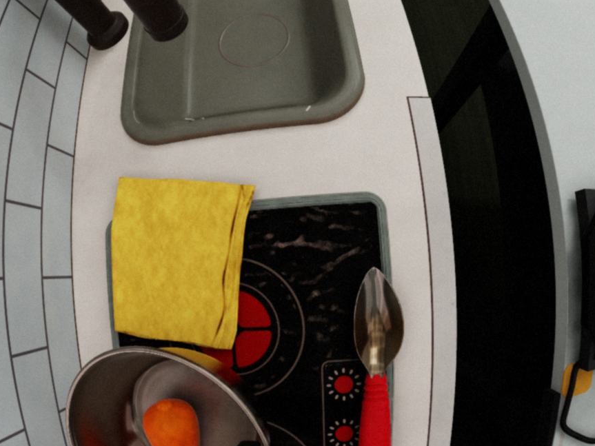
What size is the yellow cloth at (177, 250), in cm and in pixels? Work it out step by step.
True size ≈ 11.0 cm
Endpoints: (166, 340), (186, 179)
Size in the image = √((186 - 166)² + (340 - 179)²) = 162 px
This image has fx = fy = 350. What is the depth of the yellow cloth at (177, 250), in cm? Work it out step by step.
Distance = focal length · true size / size in the image = 350 · 11.0 / 162 = 23.8 cm
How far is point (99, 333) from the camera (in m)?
0.24
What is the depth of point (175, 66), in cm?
27.5
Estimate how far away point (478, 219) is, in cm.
68.8
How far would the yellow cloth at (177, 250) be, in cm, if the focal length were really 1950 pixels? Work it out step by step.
Distance = focal length · true size / size in the image = 1950 · 11.0 / 162 = 132.4 cm
